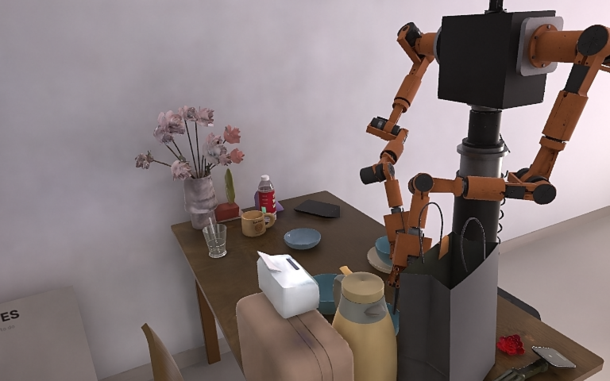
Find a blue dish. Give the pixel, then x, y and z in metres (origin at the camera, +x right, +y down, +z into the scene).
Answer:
(298, 241), at (-0.025, 0.193, 1.646)

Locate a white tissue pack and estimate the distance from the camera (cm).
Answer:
[288, 283], 84.9 cm

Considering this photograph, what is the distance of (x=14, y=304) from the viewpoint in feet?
5.454

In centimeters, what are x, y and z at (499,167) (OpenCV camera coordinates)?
(65.4, -7.6, 147.3)

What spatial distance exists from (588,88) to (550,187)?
0.256 meters

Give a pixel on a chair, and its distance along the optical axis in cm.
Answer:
[160, 367], 83.9 cm

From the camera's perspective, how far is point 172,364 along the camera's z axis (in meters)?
0.935

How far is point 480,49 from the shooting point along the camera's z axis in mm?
1325

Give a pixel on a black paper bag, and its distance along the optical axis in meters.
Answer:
[434, 286], 0.809 meters

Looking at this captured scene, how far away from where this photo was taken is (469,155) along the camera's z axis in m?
1.459

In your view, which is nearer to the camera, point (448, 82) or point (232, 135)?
point (448, 82)

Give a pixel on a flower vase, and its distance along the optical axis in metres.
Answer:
(202, 210), 1.752 metres

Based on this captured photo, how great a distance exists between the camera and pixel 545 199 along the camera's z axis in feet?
3.645

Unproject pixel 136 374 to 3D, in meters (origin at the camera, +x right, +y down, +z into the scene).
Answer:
(-0.766, 0.834, 1.985)

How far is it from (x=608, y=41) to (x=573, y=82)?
108mm

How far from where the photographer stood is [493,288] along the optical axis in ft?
3.049

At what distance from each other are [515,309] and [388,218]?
0.424 metres

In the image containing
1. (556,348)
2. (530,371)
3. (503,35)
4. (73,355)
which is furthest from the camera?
(73,355)

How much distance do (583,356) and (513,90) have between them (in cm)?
73.8

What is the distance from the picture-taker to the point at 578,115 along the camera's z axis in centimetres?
107.5

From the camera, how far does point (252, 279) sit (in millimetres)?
1419

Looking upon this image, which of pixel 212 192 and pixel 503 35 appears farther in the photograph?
pixel 212 192
